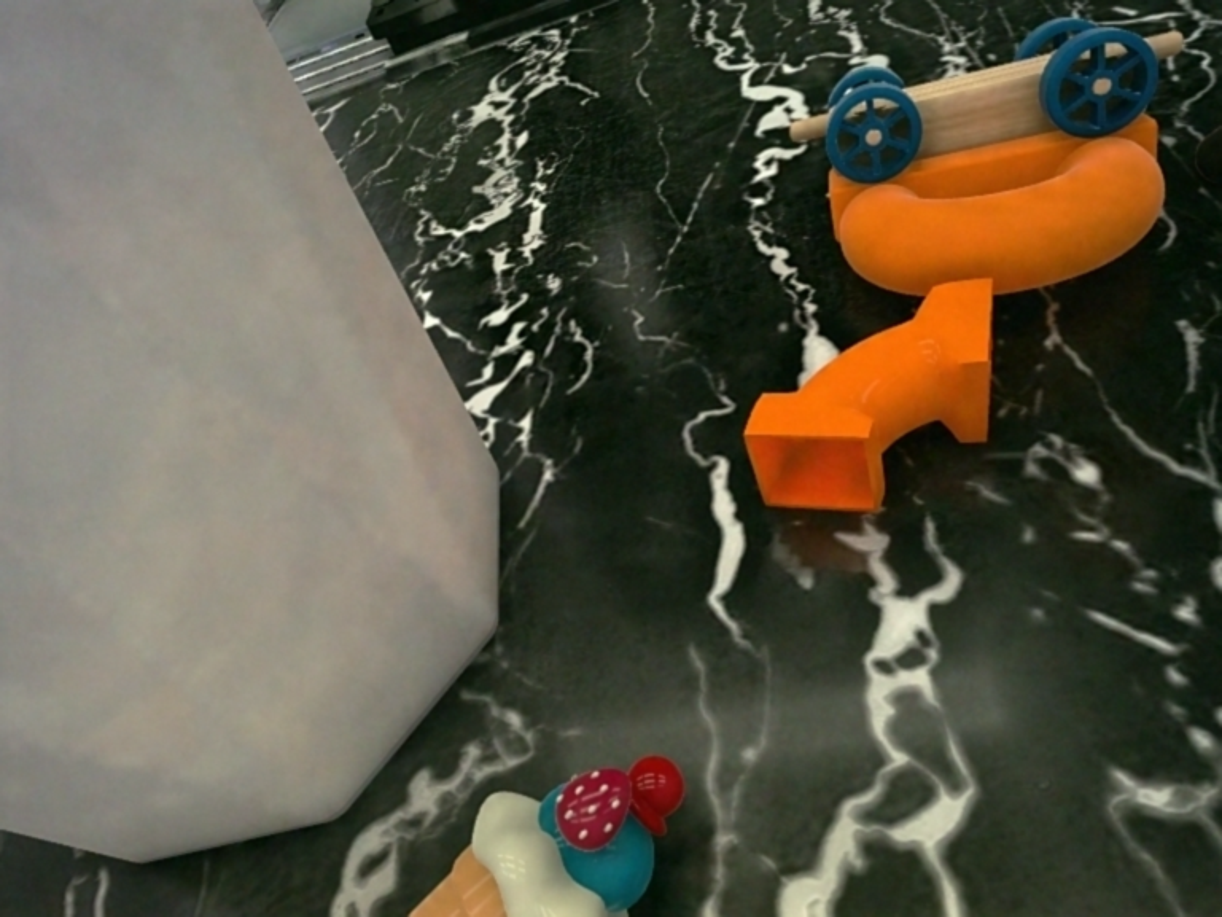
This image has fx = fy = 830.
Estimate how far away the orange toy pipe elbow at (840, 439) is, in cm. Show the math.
Physical span ≈ 7.0 cm
Edge pixels: (760, 490), (990, 346)
Span in pixels = √((990 - 760)² + (490 - 346)²) = 271 px
Depth = focal length × physical span / span in pixels = 830 × 7.0 / 271 = 21.4 cm
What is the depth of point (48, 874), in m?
0.24
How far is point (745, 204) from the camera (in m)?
0.34
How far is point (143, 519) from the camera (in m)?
0.14
